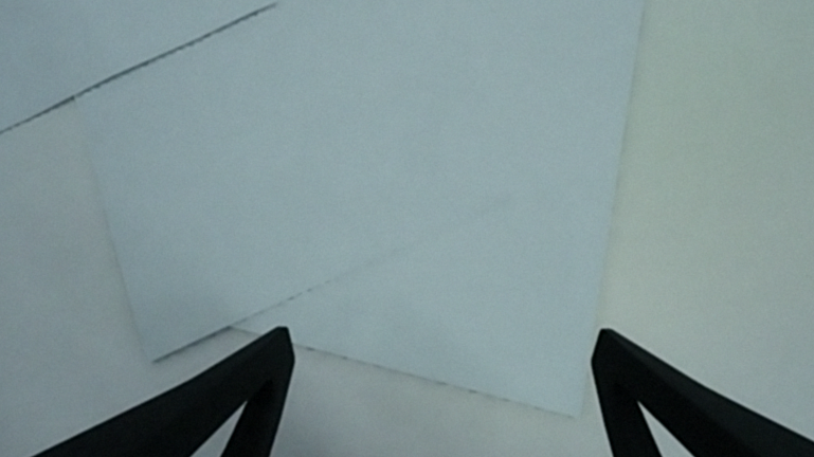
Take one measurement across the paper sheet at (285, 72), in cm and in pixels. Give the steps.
Physical size ~ 21.1 cm
Edge pixels: (92, 161), (425, 8)
Size in pixels = sqrt((425 - 92)**2 + (161 - 8)**2) = 366 px
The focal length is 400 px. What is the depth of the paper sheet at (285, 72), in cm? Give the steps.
Distance from the camera = focal length * physical size / size in pixels = 400 * 21.1 / 366 = 23.1 cm
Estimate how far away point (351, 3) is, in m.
0.244
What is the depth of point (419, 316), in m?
0.197
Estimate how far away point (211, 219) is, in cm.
21.0
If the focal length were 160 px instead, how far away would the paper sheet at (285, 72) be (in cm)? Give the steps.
Distance from the camera = focal length * physical size / size in pixels = 160 * 21.1 / 366 = 9.2 cm
